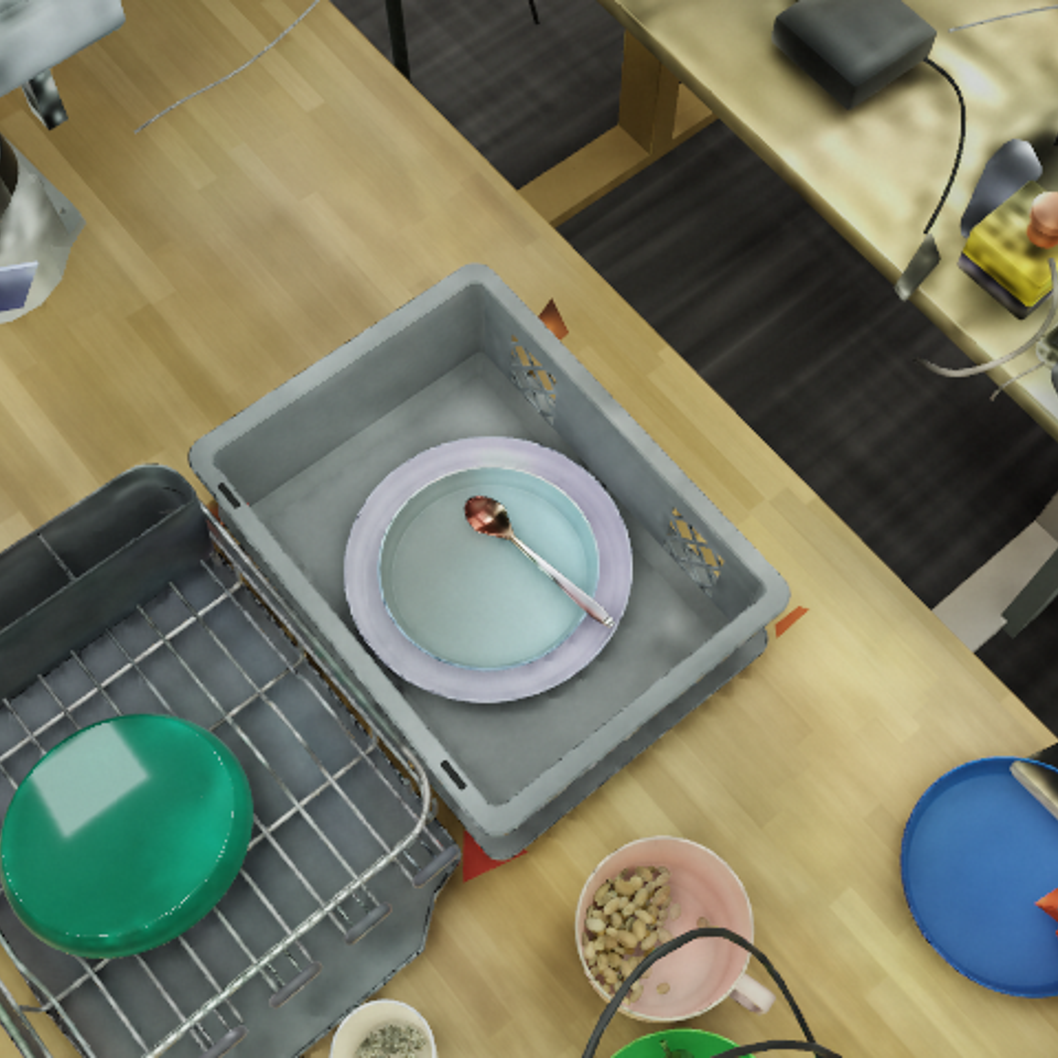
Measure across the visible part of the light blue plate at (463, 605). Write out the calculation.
Real size ≈ 18.4 cm
Opposite edges: (392, 519), (585, 616)
Apparent size = sqrt((585 - 392)^2 + (616 - 519)^2) = 216 px
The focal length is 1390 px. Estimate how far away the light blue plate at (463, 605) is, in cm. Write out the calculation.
Depth = focal length * real size / apparent size = 1390 * 18.4 / 216 = 118.4 cm
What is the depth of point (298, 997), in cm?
102.1
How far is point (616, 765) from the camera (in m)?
1.10
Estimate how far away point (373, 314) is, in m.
1.28
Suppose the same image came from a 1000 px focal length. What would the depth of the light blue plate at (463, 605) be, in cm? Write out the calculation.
Depth = focal length * real size / apparent size = 1000 * 18.4 / 216 = 85.2 cm
